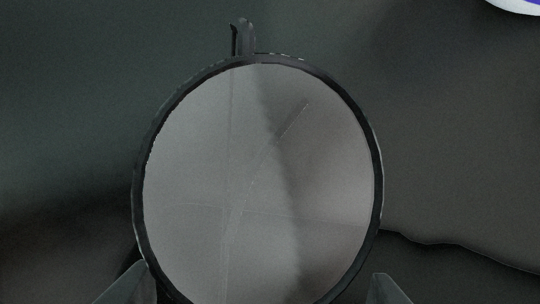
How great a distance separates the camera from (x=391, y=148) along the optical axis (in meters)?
0.224

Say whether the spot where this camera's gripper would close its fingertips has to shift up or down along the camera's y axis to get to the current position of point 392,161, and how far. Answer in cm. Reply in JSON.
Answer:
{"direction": "up", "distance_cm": 2.5}

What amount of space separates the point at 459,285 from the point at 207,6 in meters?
0.162

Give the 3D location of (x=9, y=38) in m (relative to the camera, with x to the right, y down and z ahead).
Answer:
(-0.117, -0.051, 0.226)

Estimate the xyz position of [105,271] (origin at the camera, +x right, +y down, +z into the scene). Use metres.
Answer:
(-0.072, 0.052, 0.221)

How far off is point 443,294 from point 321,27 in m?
0.126

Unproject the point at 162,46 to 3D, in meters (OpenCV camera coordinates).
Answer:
(-0.048, -0.047, 0.226)

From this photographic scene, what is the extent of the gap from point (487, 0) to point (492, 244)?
0.107m

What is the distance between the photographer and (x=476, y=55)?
0.226 metres

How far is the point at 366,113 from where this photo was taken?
225 millimetres

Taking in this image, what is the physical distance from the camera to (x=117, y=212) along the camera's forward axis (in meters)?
0.223

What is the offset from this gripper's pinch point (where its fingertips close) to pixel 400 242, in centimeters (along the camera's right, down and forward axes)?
(5.8, 1.0, 10.7)

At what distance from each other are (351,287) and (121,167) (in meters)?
0.112

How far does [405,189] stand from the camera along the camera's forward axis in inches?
8.79

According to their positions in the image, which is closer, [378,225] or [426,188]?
[378,225]

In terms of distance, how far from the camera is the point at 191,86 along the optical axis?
0.085 meters

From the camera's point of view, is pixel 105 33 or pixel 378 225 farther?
pixel 105 33

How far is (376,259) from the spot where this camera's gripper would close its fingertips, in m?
0.114

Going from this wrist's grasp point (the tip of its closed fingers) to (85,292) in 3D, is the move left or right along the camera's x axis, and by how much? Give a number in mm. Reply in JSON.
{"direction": "left", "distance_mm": 79}

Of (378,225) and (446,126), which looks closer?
(378,225)

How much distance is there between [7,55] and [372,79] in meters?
0.163

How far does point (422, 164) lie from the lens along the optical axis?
0.734 feet

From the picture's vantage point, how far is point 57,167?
22.3 cm

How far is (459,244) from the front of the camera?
0.219 m

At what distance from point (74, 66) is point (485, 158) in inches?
7.38
